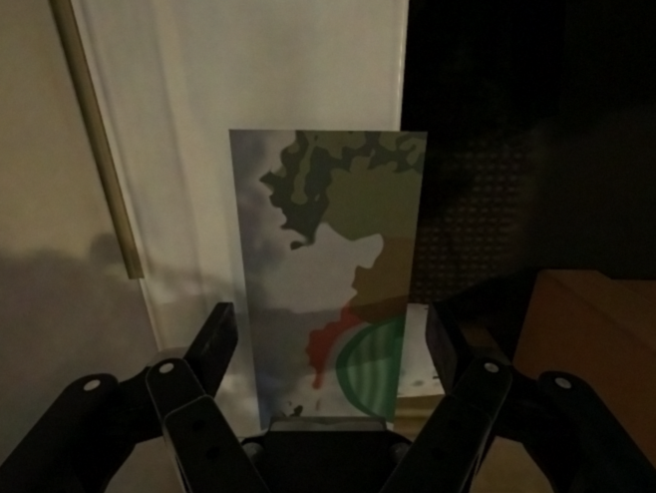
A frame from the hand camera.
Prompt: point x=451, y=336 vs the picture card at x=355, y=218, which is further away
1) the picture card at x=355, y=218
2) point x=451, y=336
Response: 1

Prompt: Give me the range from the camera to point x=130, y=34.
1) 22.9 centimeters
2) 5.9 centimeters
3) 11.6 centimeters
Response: 3

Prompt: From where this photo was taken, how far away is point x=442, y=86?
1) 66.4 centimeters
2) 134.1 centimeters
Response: 1

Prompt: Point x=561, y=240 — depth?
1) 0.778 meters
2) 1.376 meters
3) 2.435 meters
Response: 1

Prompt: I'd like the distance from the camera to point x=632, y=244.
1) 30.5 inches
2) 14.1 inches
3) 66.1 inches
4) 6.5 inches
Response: 1

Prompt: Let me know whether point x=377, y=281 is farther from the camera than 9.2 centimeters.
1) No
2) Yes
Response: 2

